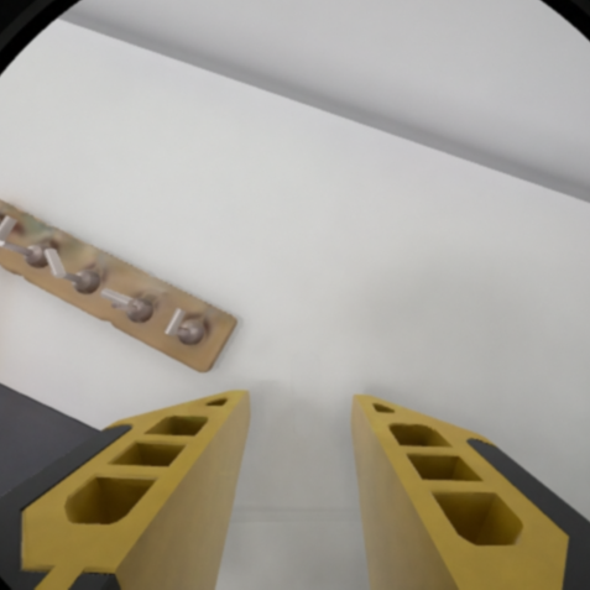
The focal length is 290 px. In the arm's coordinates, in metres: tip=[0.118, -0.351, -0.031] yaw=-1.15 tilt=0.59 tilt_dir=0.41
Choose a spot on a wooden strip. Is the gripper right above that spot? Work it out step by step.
Wooden strip: at (151, 304)
Where the gripper would land: (300, 399)
Error right in the image ≈ -0.056 m
Error up in the image ≈ 0.033 m
Image right, in the arm's axes = (cos(yaw), sin(yaw)) = (cos(-1.15), sin(-1.15)) = (0.408, -0.913)
Image up, in the arm's axes = (-sin(yaw), cos(yaw)) = (0.913, 0.408)
Move = error right · image right + error up · image up = -0.056 · (0.408, -0.913) + 0.033 · (0.913, 0.408) = (0.007, 0.065) m
Target = tip + move = (0.118, -0.351) + (0.007, 0.065) = (0.125, -0.286) m
Distance to move = √(0.007² + 0.065²) = 0.065 m
Lined up (within 0.02 m)? 0.065 ≥ 0.02, so no
